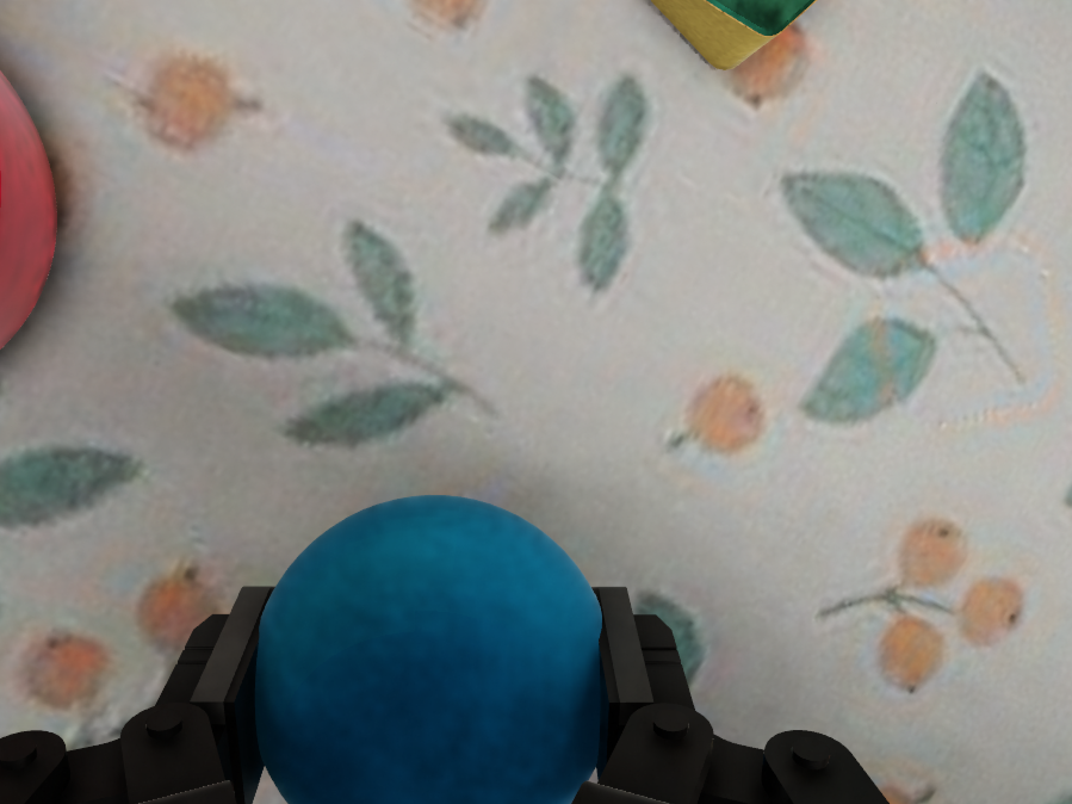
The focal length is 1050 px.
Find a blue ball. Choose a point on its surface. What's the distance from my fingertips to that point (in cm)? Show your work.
Where the fingertips would meet: pixel (435, 639), depth ≈ 19.1 cm
Blue ball: pixel (478, 744), depth ≈ 15.3 cm
Ahead = object depth - fingertip depth = 15.3 - 19.1 = -3.8 cm
Right of the fingertips ≈ 0.9 cm
Down from the fingertips ≈ 0.8 cm
Distance = √(ahead² + right² + down²) = √((-3.8)² + 0.9² + 0.8²) = 4.0 cm
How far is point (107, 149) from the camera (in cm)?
25.8
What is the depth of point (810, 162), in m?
0.29
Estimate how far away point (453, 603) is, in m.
0.16
